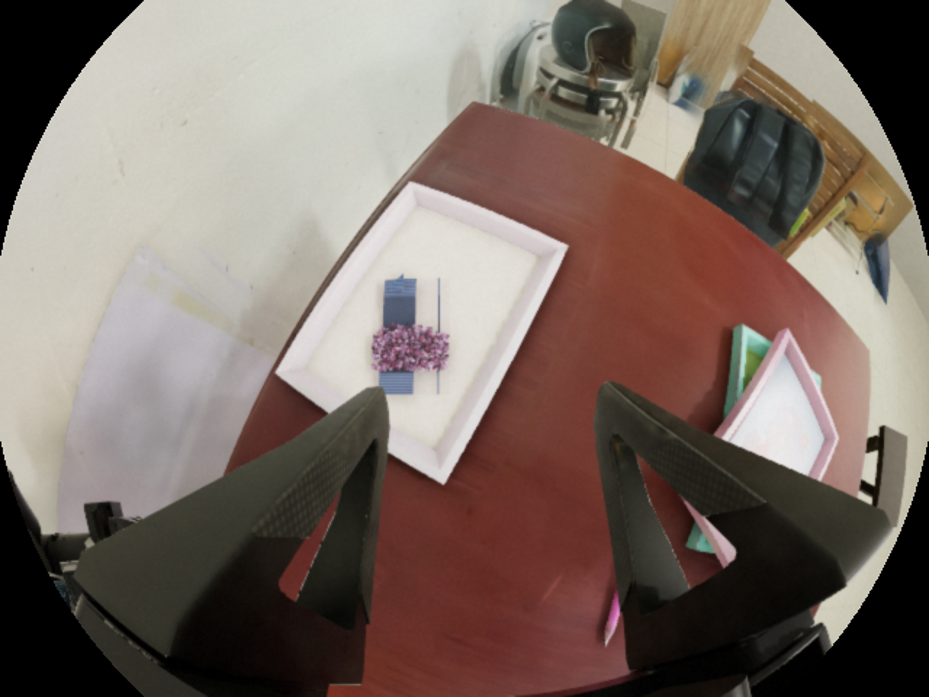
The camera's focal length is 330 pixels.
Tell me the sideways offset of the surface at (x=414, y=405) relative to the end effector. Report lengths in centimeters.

left 4.0 cm

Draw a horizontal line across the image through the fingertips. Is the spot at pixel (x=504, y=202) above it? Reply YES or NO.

YES

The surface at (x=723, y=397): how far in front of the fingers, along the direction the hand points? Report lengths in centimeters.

8.0 cm

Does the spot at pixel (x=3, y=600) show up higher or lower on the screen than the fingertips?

lower

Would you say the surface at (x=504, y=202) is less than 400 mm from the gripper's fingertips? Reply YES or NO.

YES

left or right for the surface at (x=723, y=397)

right

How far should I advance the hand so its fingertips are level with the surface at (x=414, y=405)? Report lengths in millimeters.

84 mm

